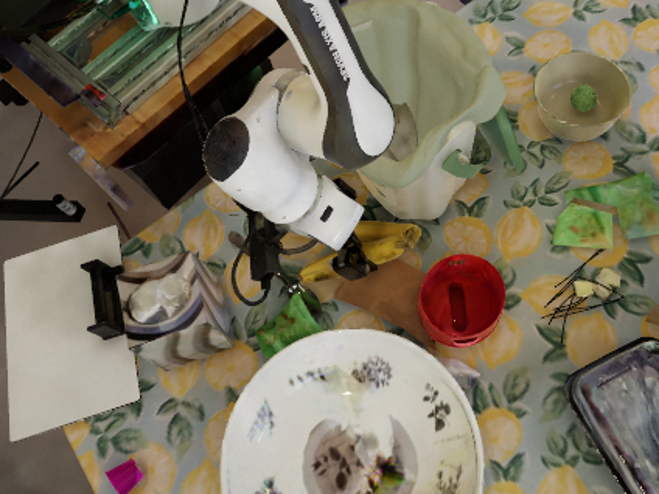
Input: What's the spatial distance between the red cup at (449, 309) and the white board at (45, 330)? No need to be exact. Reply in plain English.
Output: Measured in 3D, the distance from the red cup at (449, 309) to the white board at (45, 330) is 62 centimetres.
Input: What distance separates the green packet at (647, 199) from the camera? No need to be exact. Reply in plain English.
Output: Along the camera's viewing axis, the green packet at (647, 199) is 96 centimetres out.
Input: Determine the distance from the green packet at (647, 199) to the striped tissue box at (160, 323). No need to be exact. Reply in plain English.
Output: From the green packet at (647, 199) to the striped tissue box at (160, 323) it is 72 centimetres.
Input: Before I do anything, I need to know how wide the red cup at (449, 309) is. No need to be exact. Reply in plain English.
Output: The width across the red cup at (449, 309) works out to 12 centimetres.
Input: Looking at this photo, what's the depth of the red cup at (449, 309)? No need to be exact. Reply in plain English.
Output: The distance from the camera to the red cup at (449, 309) is 92 centimetres.
